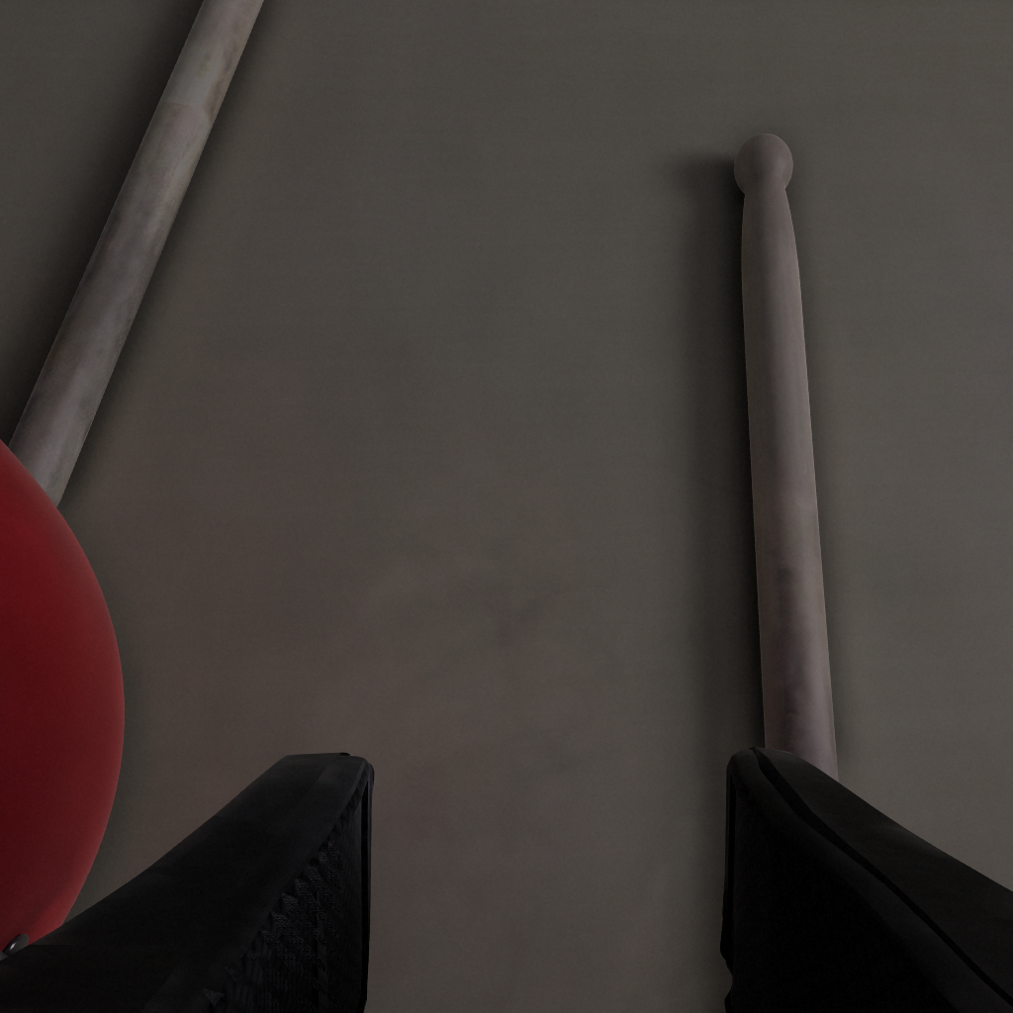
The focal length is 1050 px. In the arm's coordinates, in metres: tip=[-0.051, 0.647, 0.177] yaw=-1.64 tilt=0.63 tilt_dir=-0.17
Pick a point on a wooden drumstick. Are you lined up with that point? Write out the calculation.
Wooden drumstick: pixel (801, 625)
Where the gripper would land if it went straight down: (480, 908)
Gap right in the image ≈ 0.067 m
Gap up in the image ≈ 0.057 m
Image right, in the arm's axes = (cos(yaw), sin(yaw)) = (cos(-1.64), sin(-1.64)) = (-0.069, -0.998)
Image up, in the arm's axes = (-sin(yaw), cos(yaw)) = (0.998, -0.069)
Move = gap right · image right + gap up · image up = 0.067 · (-0.069, -0.998) + 0.057 · (0.998, -0.069) = (0.052, -0.071) m
New position = tip + move = (-0.051, 0.647) + (0.052, -0.071) = (0.001, 0.576) m
Distance to move = √(0.052² + (-0.071)²) = 0.088 m
Lined up (within 0.02 m)? 0.088 ≥ 0.02, so no
